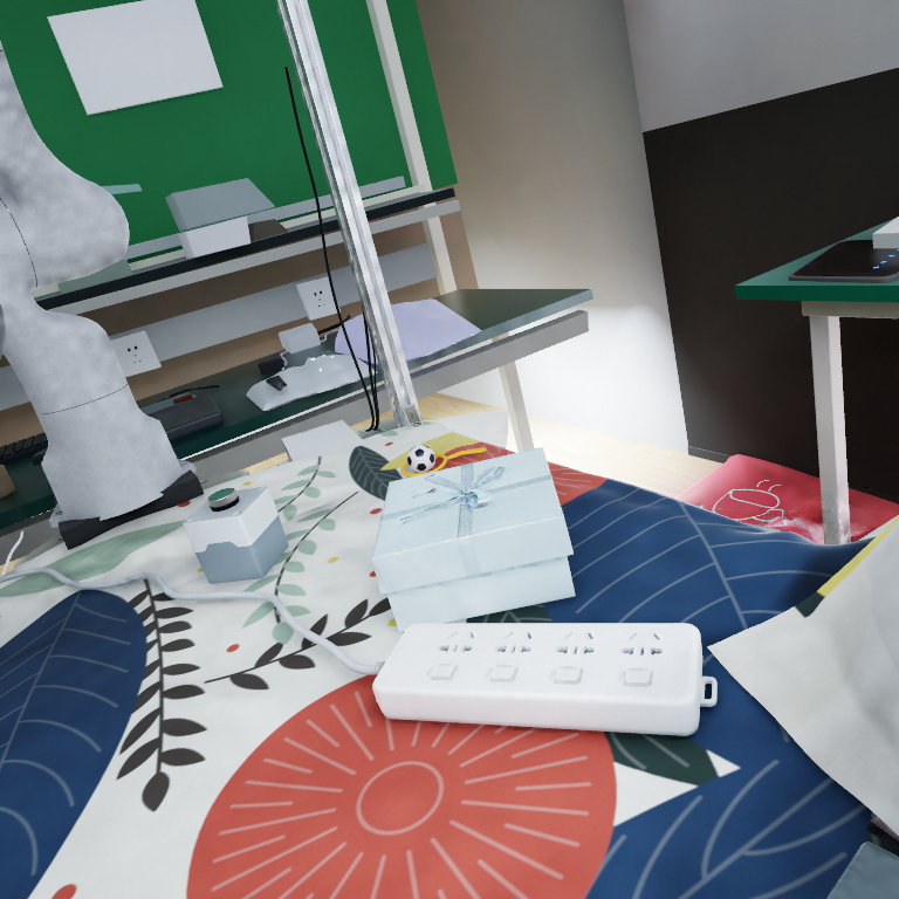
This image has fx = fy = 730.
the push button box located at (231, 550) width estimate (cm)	9.1
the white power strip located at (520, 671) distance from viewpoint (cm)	46.1
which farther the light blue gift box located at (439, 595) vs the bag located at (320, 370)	bag
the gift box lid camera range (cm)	56.4
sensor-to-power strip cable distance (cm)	70.8
